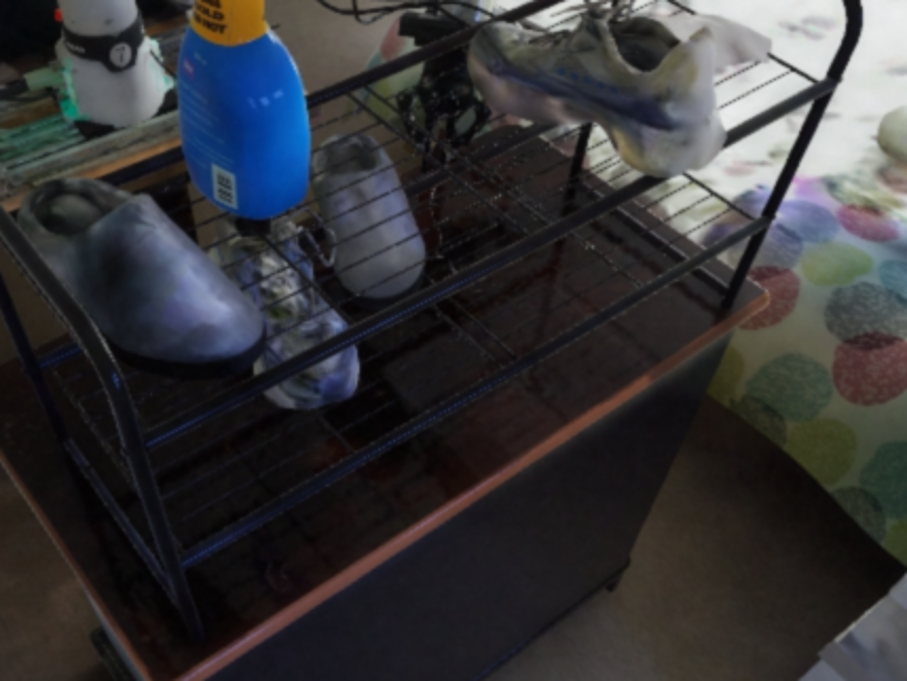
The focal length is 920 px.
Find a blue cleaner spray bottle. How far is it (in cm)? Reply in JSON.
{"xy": [235, 75], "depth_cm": 70.4}
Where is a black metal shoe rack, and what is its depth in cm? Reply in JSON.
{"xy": [134, 440], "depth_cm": 64.2}
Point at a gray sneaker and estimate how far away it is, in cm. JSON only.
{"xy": [648, 89], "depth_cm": 78.3}
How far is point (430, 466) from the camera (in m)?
1.036
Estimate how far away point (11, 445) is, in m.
1.050
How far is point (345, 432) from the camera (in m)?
1.064
